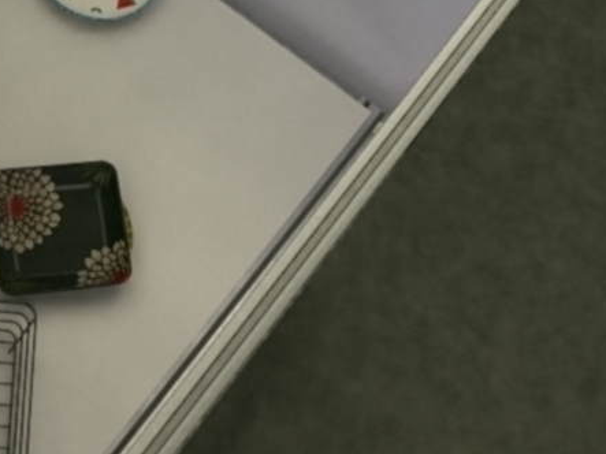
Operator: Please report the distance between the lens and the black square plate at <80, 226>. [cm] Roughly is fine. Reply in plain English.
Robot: Roughly 249 centimeters from the viewpoint.
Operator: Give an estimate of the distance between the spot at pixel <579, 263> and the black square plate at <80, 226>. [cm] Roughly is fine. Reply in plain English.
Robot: 147 centimeters
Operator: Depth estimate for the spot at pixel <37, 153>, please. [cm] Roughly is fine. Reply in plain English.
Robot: 256 centimeters, roughly.
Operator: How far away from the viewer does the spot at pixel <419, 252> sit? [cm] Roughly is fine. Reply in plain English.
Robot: I'd say 355 centimeters.
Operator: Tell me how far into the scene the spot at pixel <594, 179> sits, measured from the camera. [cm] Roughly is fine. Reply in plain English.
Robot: Somewhere near 373 centimeters.
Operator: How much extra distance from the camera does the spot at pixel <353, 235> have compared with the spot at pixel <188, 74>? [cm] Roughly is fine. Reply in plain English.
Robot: Around 83 centimeters deeper.
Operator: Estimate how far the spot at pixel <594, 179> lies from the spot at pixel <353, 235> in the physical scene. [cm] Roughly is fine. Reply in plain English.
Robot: It comes to 59 centimeters.
